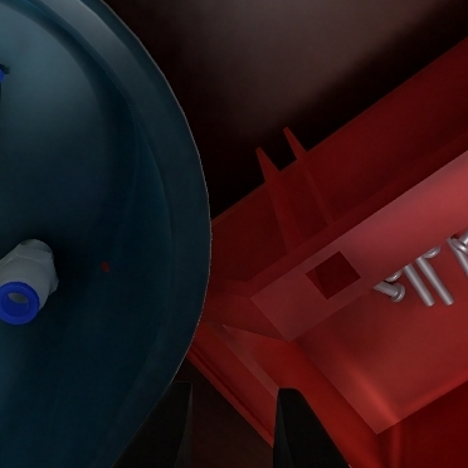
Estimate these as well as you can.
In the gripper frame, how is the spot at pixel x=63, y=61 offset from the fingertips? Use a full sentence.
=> It's 41 mm to the left, 33 mm up and 72 mm forward in the gripper's frame.
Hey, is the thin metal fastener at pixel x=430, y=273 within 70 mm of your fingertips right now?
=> No
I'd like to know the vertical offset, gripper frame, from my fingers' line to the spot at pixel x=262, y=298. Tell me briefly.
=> The spot at pixel x=262, y=298 is 14 mm up.
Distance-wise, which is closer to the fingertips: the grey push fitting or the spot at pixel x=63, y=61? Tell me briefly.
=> The grey push fitting sits closer.
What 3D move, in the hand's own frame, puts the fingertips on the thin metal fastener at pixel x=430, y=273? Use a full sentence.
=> The gripper should go 50 mm to the right, 21 mm down and 74 mm forward.
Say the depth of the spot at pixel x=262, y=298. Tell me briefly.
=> About 111 mm from the camera.
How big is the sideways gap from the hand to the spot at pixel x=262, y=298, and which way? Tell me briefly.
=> Probably 4 mm to the right.
